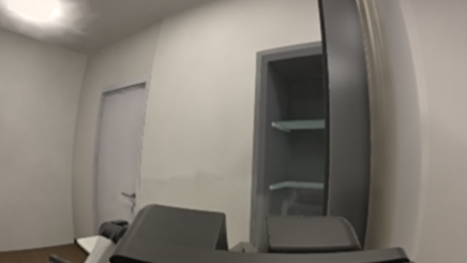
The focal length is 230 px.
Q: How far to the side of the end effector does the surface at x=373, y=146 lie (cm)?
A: Right: 8.6 cm
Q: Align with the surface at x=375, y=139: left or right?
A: Right
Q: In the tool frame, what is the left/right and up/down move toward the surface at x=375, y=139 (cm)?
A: Right: 8.7 cm, then up: 7.0 cm
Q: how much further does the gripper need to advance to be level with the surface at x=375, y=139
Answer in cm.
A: 2.5 cm
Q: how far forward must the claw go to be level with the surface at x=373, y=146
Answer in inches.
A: 0.9 in
